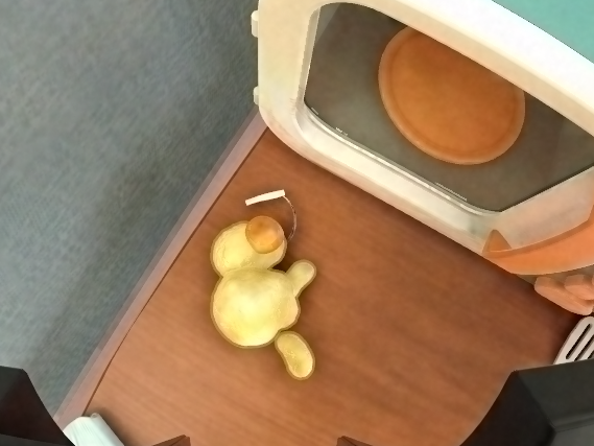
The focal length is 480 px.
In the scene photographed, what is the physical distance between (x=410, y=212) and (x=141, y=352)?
0.153 metres

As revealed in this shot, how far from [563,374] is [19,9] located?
6.21 inches

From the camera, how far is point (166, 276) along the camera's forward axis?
23.3 cm

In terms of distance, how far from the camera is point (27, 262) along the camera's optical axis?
18.9cm

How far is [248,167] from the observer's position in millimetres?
247

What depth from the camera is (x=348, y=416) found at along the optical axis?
22.6 cm

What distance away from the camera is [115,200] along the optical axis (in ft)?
0.770

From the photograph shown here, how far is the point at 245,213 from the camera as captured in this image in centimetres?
24.2

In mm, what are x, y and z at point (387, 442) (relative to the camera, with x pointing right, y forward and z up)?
(48, 225, -112)

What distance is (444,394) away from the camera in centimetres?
23.1

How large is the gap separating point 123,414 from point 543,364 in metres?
0.227

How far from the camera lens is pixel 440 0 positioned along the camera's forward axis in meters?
0.104

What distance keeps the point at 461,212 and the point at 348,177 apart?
0.059 metres

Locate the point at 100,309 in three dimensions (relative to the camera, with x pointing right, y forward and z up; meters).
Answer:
(-0.121, 0.276, -0.055)
